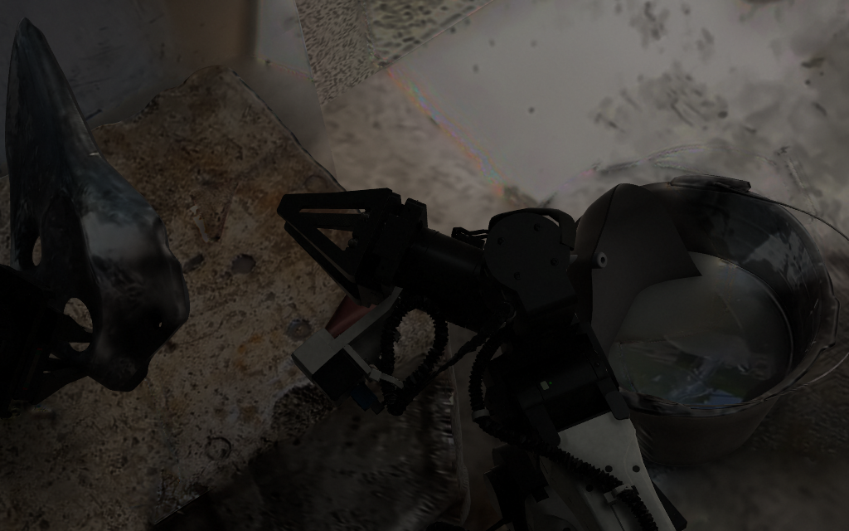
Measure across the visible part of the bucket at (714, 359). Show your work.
Physical size ~ 30.0 cm
Opposite edges: (708, 462), (758, 194)
Apparent size = sqrt((758 - 708)**2 + (462 - 194)**2) = 273 px
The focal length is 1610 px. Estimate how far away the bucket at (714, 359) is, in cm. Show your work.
Depth = focal length * physical size / apparent size = 1610 * 30.0 / 273 = 176.9 cm
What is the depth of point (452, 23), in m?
2.188
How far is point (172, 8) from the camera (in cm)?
162.4
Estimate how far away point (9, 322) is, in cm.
117.0
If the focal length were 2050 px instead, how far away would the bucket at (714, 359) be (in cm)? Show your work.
Depth = focal length * physical size / apparent size = 2050 * 30.0 / 273 = 225.3 cm
